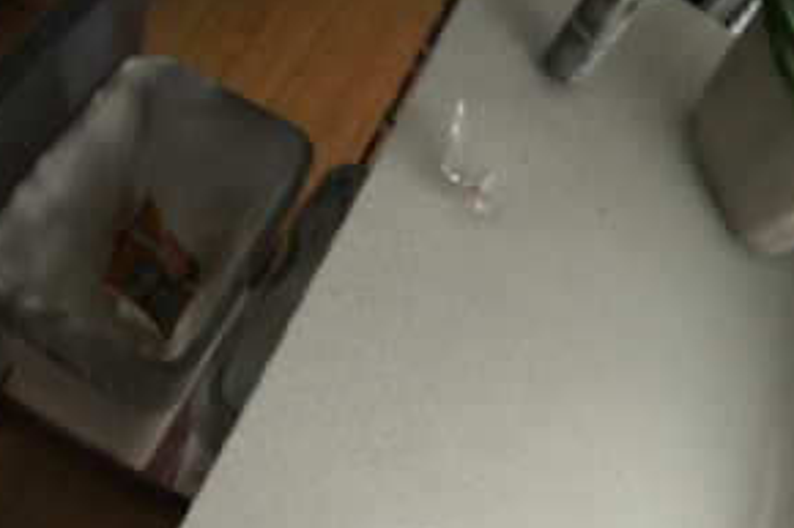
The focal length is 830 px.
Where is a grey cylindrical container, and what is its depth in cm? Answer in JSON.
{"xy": [614, 1], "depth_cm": 75.6}
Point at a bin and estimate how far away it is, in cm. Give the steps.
Location: (80, 190)
Endpoints: (21, 183), (235, 309)
Apparent size = sqrt((235 - 21)**2 + (309 - 183)**2) = 248 px
Actual size ~ 27.5 cm
Distance = focal length * actual size / apparent size = 830 * 27.5 / 248 = 92.0 cm
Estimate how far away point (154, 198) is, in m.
1.220
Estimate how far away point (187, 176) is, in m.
1.150
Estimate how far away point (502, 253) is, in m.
0.733
